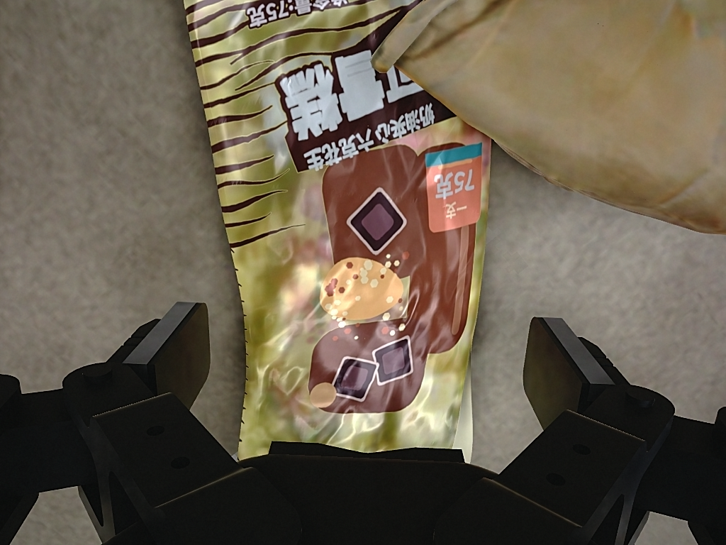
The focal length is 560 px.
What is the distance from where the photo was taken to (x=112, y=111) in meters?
0.160

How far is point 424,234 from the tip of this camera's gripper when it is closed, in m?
0.033

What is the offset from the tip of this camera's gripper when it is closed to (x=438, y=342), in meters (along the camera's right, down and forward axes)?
(0.021, 0.004, 0.011)

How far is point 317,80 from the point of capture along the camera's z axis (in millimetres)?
142

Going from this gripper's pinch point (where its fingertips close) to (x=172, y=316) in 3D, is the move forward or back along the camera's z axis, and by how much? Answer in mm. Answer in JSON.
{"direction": "back", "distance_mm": 21}

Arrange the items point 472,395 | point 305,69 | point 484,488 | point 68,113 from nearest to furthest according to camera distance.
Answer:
point 484,488 → point 305,69 → point 68,113 → point 472,395

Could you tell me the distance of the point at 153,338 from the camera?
0.123 metres

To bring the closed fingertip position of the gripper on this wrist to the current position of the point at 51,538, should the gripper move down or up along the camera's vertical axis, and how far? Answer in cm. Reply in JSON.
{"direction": "down", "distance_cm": 8.3}

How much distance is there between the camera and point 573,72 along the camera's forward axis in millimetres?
103

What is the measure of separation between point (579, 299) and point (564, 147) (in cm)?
8.0

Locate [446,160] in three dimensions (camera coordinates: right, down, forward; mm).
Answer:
(23, -31, 158)

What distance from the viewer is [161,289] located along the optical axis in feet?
0.582

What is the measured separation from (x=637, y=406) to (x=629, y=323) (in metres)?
0.085

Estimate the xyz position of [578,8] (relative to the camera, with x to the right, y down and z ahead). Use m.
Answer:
(0.039, -0.047, 0.101)

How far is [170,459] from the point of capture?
75 millimetres

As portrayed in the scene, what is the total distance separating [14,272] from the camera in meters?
0.176

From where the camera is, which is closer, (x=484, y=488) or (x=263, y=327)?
(x=484, y=488)

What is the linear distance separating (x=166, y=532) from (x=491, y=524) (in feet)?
0.121

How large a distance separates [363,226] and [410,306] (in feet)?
0.092

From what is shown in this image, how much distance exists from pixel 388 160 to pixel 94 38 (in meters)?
0.087

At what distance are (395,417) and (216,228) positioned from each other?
0.078 metres

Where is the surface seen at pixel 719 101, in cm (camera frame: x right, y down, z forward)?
(6.5, -3.1, 10.2)

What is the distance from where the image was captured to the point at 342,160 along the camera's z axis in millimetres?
150

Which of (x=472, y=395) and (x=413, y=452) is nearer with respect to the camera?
(x=413, y=452)

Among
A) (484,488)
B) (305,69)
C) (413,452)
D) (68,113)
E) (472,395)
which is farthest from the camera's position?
(472,395)

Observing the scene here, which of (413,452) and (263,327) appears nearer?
(413,452)

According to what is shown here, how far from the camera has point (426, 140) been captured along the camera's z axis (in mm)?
155
